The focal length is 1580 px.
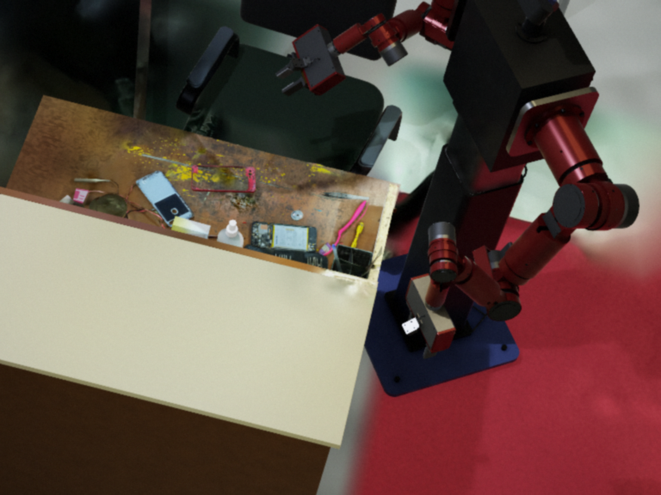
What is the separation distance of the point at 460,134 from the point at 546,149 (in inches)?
15.92

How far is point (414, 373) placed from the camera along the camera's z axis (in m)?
4.438

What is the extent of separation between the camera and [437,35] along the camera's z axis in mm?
3954

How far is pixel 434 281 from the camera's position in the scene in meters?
3.316

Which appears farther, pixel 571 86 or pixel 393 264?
pixel 393 264

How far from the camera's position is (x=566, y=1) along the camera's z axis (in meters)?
5.167

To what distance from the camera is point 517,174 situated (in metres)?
3.868

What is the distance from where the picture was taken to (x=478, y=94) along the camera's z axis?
3.613 m

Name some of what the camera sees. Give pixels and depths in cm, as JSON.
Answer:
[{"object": "phone back cover", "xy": [171, 201], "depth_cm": 378.2}, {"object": "opened black phone", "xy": [288, 241], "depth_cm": 376.6}]

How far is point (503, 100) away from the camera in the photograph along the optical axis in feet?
11.472

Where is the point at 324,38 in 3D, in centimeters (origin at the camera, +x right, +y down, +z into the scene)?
(-1.4, -51.0, 384.4)

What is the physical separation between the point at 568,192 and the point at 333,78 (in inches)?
29.23

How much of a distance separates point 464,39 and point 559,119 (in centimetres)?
32.5

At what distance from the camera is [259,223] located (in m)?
3.784

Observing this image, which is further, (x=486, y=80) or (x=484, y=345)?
(x=484, y=345)

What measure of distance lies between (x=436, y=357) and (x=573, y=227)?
3.994ft

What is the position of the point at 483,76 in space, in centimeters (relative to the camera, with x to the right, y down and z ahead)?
(34.5, -38.6, 356.7)

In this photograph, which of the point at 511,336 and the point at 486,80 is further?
the point at 511,336
